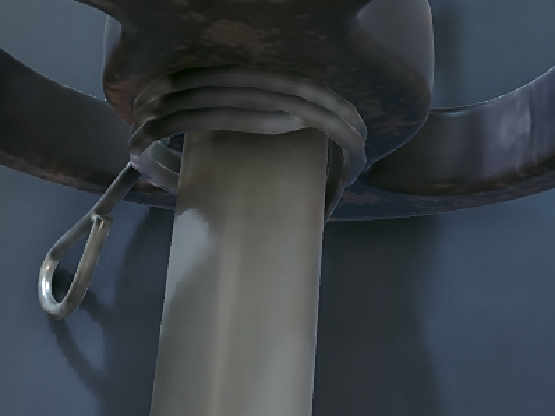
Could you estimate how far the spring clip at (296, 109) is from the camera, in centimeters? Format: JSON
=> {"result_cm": 14.8}
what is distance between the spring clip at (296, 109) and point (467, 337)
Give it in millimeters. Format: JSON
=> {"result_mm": 109}
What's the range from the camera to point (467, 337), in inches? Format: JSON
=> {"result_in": 9.2}
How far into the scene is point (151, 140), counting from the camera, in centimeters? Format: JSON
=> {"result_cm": 15.4}
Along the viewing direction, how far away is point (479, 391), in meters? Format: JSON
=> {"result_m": 0.229}
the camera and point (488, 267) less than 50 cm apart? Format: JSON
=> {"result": true}
